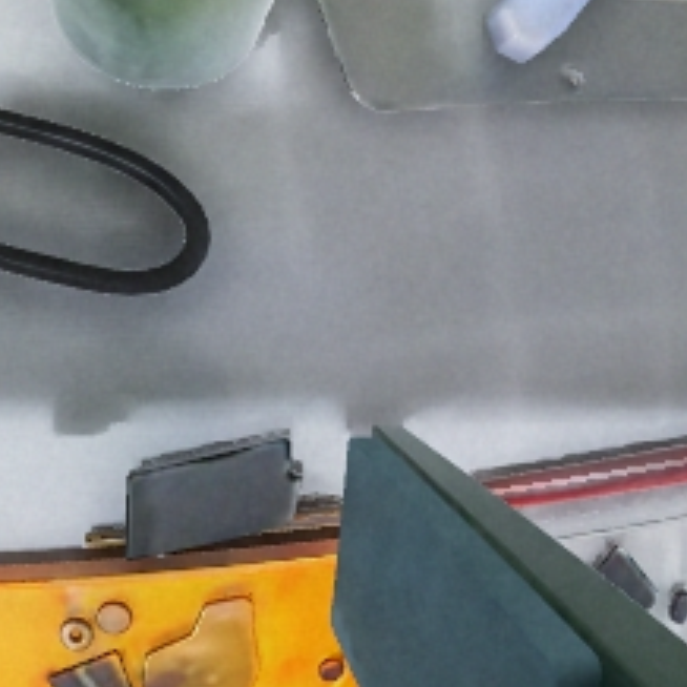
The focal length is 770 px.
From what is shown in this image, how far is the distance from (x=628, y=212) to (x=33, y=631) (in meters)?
0.144

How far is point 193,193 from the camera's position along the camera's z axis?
0.131m

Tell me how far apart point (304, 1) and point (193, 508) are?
9.5 cm

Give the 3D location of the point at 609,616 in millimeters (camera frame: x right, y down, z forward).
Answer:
(17, 16, 42)

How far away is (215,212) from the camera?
0.132 m

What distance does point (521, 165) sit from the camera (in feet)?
0.485

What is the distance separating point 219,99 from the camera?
0.433ft

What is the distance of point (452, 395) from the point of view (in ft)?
0.474

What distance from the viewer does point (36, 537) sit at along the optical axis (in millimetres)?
124

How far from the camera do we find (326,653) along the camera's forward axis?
5.38 inches

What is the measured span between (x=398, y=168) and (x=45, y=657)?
111mm

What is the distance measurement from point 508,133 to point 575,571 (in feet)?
0.377

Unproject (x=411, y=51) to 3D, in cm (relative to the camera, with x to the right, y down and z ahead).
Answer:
(1.5, -5.5, 13.9)

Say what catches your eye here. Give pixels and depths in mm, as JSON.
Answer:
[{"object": "small dark grey box", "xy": [196, 493], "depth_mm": 125}]

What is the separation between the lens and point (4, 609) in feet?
0.396
